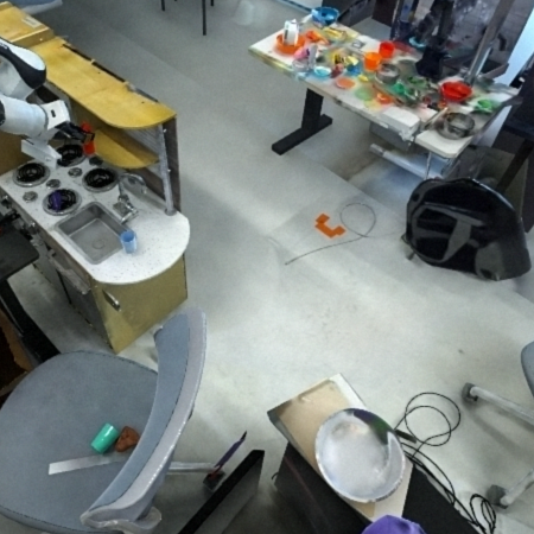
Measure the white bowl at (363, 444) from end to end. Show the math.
Actual span ≈ 20.9 cm
Edge pixels: (330, 485), (389, 426)
Span in the image = √((389 − 330)² + (485 − 426)²) = 83 px
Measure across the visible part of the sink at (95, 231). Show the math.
Actual span ≈ 19.0 cm
Edge pixels: (77, 251), (113, 213)
Span in the image = √((113 − 77)² + (251 − 213)²) = 52 px
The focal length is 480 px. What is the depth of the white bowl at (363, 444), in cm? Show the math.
Depth = focal length × actual span / span in the image = 480 × 20.9 / 83 = 120.9 cm
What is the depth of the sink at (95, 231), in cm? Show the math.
Depth = focal length × actual span / span in the image = 480 × 19.0 / 52 = 175.4 cm
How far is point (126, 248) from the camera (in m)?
1.587
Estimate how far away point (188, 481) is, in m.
1.676
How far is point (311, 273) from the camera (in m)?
2.285
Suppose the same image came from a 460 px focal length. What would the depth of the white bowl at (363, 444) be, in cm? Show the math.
Depth = focal length × actual span / span in the image = 460 × 20.9 / 83 = 115.8 cm
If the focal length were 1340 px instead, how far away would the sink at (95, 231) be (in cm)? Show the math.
Depth = focal length × actual span / span in the image = 1340 × 19.0 / 52 = 489.6 cm
